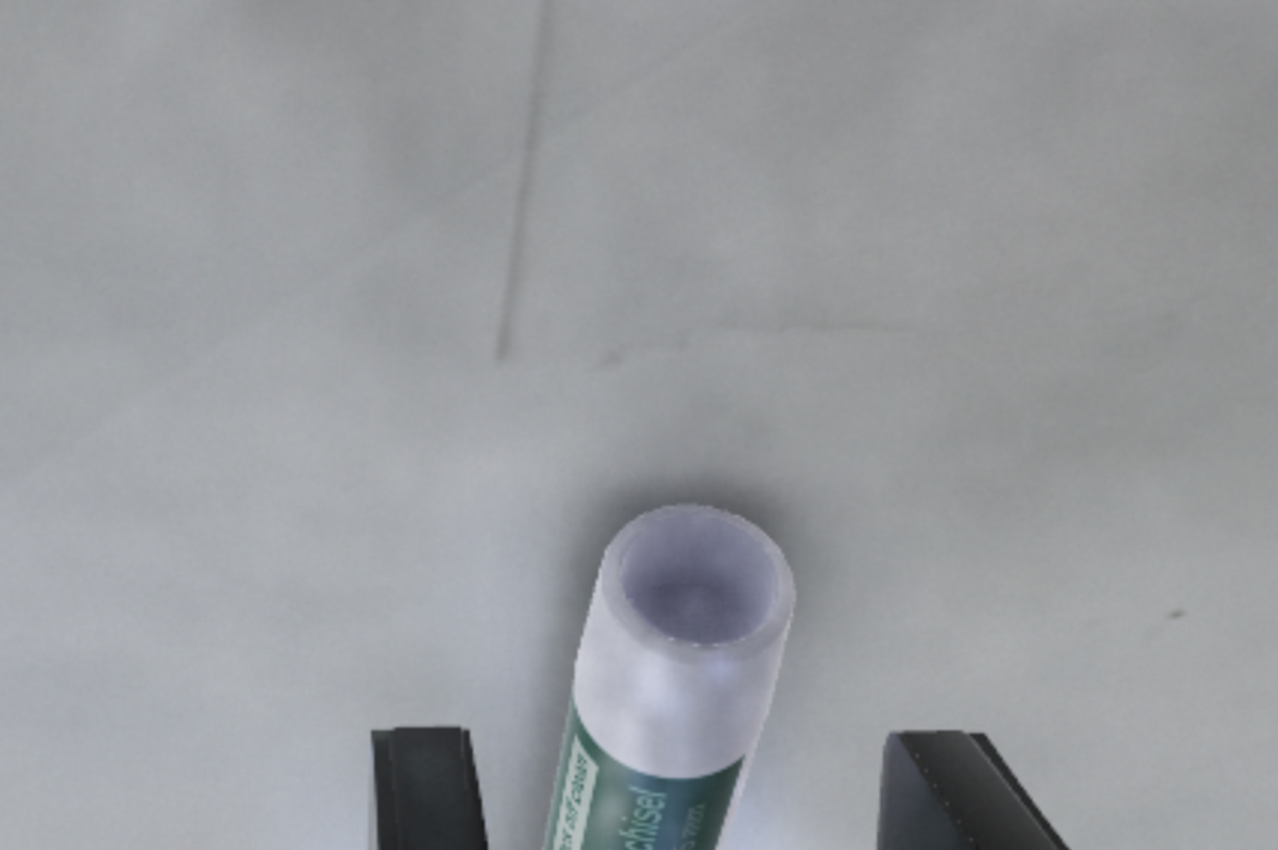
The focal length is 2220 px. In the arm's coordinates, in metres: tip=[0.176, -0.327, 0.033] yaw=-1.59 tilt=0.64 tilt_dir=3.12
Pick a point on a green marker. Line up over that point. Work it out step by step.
Green marker: at (656, 779)
Going straight down, the gripper lands at: (654, 743)
Error right in the picture ~ 0.001 m
Error up in the picture ~ -0.005 m
Picture right, in the arm's axes = (cos(yaw), sin(yaw)) = (cos(-1.59), sin(-1.59)) = (-0.019, -1.000)
Picture up, in the arm's axes = (-sin(yaw), cos(yaw)) = (1.000, -0.019)
Move = error right * picture right + error up * picture up = 0.001 * (-0.019, -1.000) + (-0.005) * (1.000, -0.019) = (-0.005, -0.001) m
New position = tip + move = (0.176, -0.327) + (-0.005, -0.001) = (0.171, -0.328) m
Distance to move = sqrt((-0.005)**2 + (-0.001)**2) = 0.005 m
Lined up to begin with (within 0.02 m)? 0.005 < 0.02, so yes
